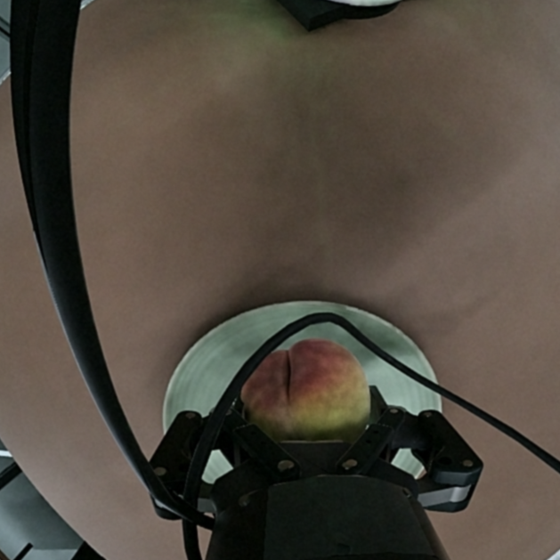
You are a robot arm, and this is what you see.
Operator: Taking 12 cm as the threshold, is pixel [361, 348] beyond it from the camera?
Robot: yep
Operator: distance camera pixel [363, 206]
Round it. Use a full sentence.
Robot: In camera coordinates, pixel [363, 206] has a depth of 23 cm.
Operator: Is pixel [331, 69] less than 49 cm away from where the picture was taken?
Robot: yep
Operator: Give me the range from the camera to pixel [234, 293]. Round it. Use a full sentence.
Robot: Looking through the camera, pixel [234, 293] is about 24 cm away.
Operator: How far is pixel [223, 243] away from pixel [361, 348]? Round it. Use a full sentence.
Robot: The distance from pixel [223, 243] to pixel [361, 348] is 14 cm.
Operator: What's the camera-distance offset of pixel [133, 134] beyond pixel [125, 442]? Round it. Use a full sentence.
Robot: Taking pixel [125, 442] as the reference, pixel [133, 134] is farther away by 19 cm.
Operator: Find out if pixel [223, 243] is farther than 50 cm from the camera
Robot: nope
